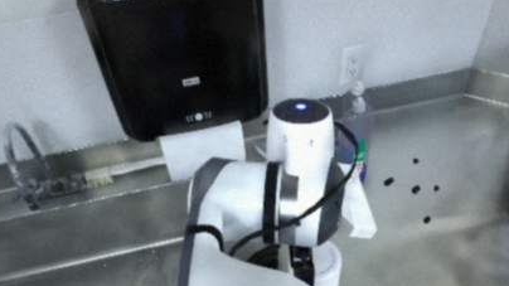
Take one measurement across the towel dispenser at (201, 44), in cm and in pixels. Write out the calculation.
Actual span ≈ 34.6 cm
Opposite edges: (93, 51), (265, 41)
Span in pixels = √((265 − 93)² + (51 − 41)²) = 172 px
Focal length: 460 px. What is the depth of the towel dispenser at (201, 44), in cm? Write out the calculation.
Depth = focal length × actual span ÷ span in pixels = 460 × 34.6 ÷ 172 = 92.5 cm
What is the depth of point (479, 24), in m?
1.24
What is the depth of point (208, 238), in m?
0.43
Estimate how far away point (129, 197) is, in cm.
127.6
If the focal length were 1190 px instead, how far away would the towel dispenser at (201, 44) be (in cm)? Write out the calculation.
Depth = focal length × actual span ÷ span in pixels = 1190 × 34.6 ÷ 172 = 239.4 cm
